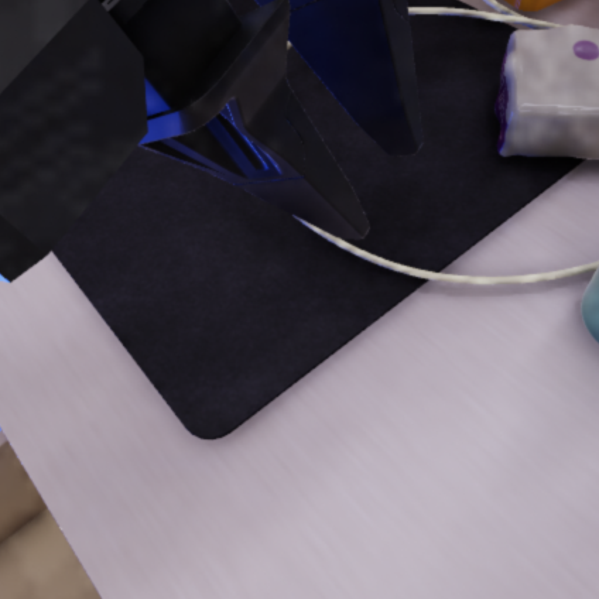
As for the point at (366, 307) and the point at (86, 141), the farther away is the point at (366, 307).
In camera coordinates, the off-white cable at (370, 257) has a depth of two hundred forty-two millimetres.
Looking at the point at (499, 493) and the point at (447, 264), what sits nearer the lens is the point at (499, 493).
The camera depth at the point at (167, 447) is two hundred nine millimetres.
The nearer to the camera, of the point at (594, 334) and the point at (352, 226), is the point at (352, 226).
